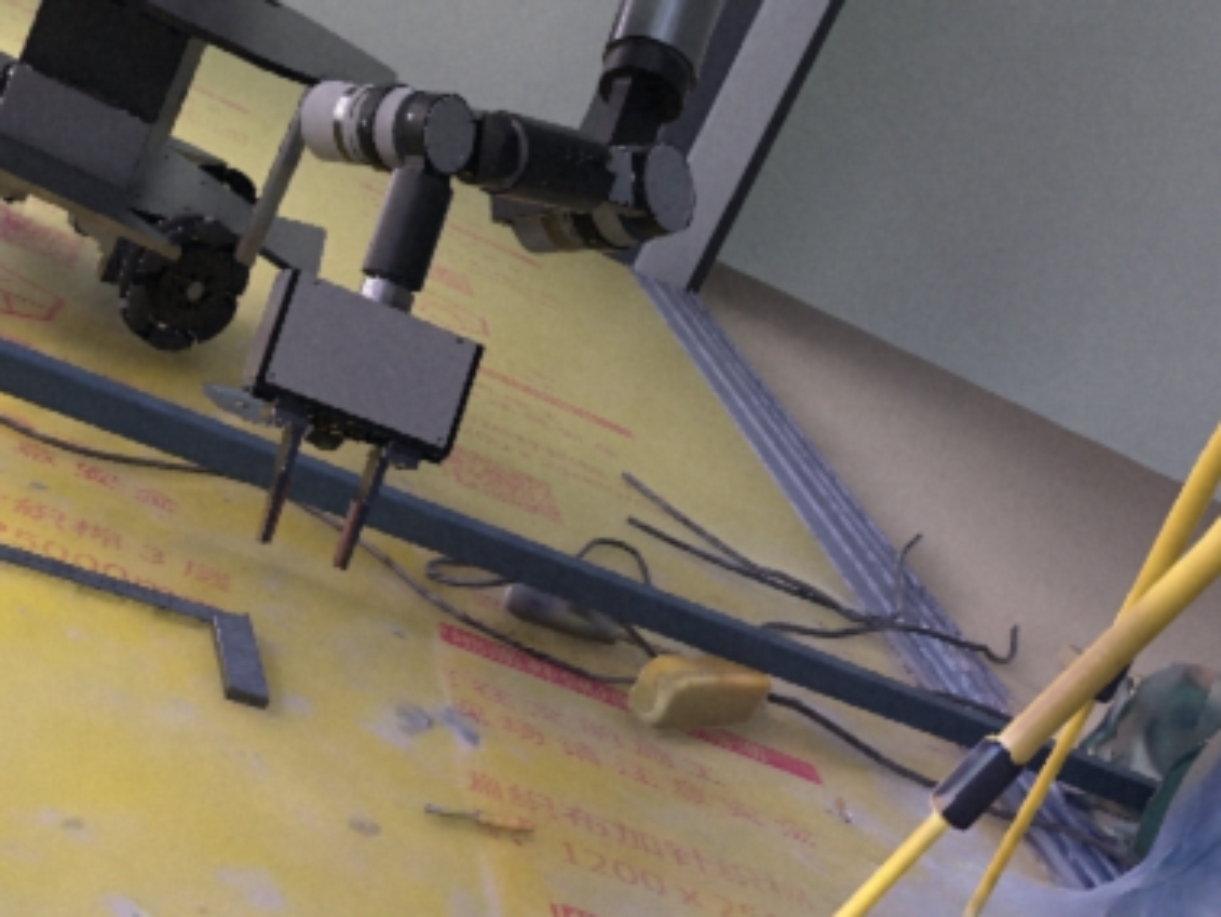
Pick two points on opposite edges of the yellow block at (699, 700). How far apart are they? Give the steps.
Real span ≈ 6.5 cm
Edges: (699, 654), (699, 729)
Span in the image = 729 - 654 = 75 px
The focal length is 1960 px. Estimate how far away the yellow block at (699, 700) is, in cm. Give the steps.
Depth = focal length · real span / span in the image = 1960 · 6.5 / 75 = 169.9 cm
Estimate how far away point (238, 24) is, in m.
1.826
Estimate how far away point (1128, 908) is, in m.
1.633
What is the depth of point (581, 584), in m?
1.614
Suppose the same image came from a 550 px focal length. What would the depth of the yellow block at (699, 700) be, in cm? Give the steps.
Depth = focal length · real span / span in the image = 550 · 6.5 / 75 = 47.7 cm
